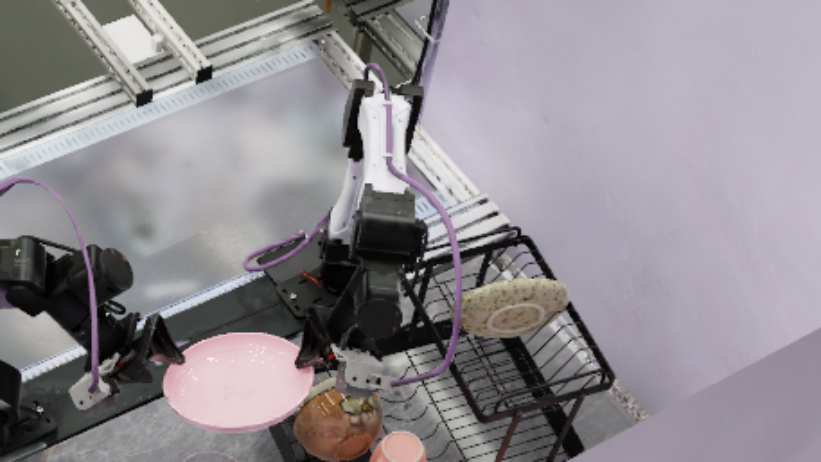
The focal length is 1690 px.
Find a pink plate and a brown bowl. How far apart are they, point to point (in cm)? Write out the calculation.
Pink plate: pixel (238, 399), depth ≈ 223.0 cm
Brown bowl: pixel (329, 426), depth ≈ 232.5 cm
Offset in the image plane ≈ 13.0 cm
Depth offset = 232.5 - 223.0 = 9.5 cm
Straight-line distance = √(offset in the image plane² + depth offset²) = √(13.0² + 9.5²) = 16.1 cm
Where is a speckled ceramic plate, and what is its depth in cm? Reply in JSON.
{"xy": [529, 313], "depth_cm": 227.6}
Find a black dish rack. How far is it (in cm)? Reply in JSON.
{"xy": [550, 399], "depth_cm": 222.3}
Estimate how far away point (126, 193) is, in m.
2.676
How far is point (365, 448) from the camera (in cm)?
237.2
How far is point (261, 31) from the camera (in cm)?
290.9
